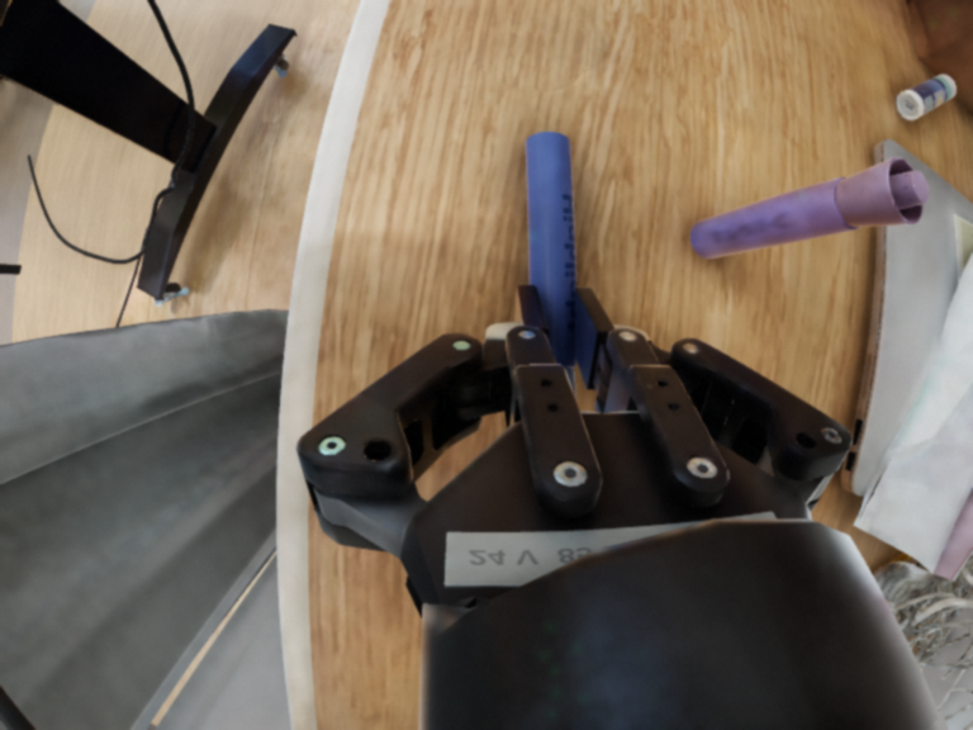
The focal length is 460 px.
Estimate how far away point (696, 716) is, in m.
0.027
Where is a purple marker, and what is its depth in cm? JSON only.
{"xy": [788, 223], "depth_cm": 12.3}
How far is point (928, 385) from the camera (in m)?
0.188
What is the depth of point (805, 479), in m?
0.087
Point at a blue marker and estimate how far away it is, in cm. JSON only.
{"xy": [558, 195], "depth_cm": 16.1}
